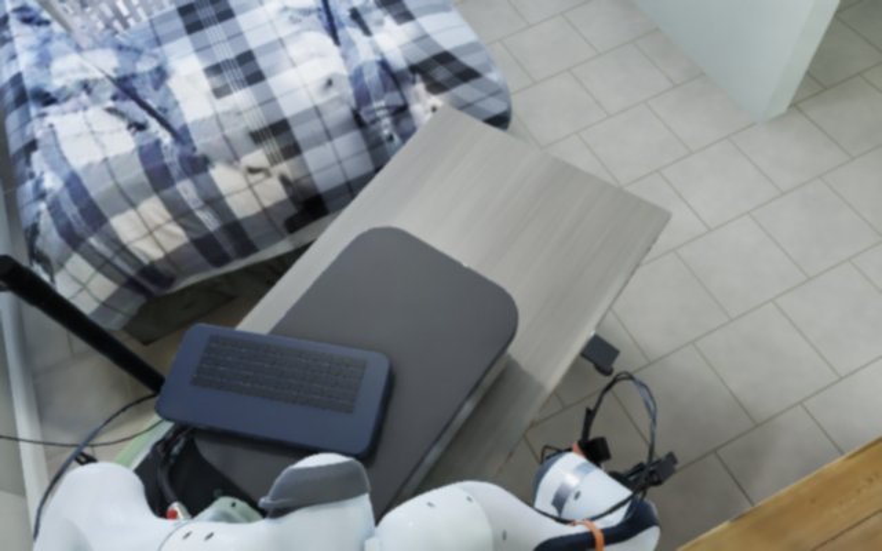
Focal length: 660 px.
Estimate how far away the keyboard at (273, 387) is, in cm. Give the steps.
Physical span ≈ 37.2 cm
Endpoints: (170, 367), (382, 408)
Span in the image = √((382 − 170)² + (408 − 367)²) = 216 px
Distance from the camera = focal length × physical span ÷ span in the image = 660 × 37.2 ÷ 216 = 113.7 cm
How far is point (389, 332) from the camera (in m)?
1.127
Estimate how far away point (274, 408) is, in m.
1.054
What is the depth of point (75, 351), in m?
2.232
